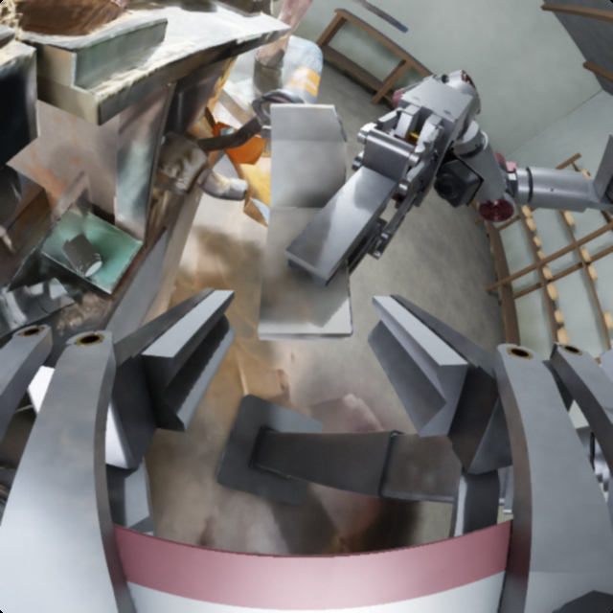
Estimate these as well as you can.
Let me know the depth of the small grey cylinder located at [78, 255].
25.5 cm
Let me know the depth of the point at [537, 188].
39.8 cm
Let me know the depth of the silvery grey roll located at [53, 297].
24.6 cm
Let me know the depth of the point at [227, 453].
108.8 cm
Let me know the depth of the point at [215, 306].
9.1 cm
Let me know the depth of the point at [180, 316].
7.7 cm
